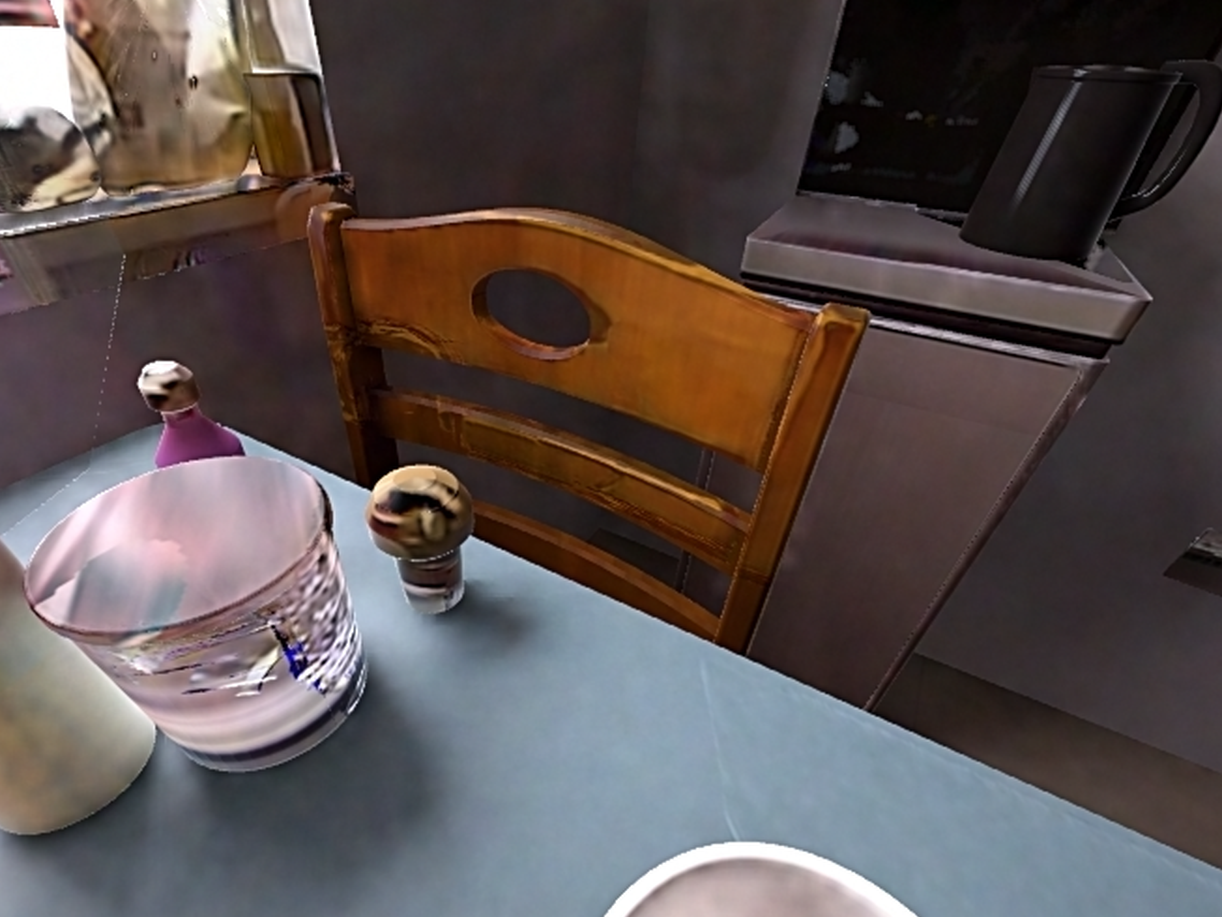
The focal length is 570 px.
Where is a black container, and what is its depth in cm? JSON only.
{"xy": [1091, 158], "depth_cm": 55.9}
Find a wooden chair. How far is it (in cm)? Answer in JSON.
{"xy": [713, 339], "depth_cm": 34.1}
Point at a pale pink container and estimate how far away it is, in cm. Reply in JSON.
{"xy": [261, 710], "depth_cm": 21.8}
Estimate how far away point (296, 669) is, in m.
0.22
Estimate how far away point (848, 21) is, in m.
0.72
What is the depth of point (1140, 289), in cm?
54.6
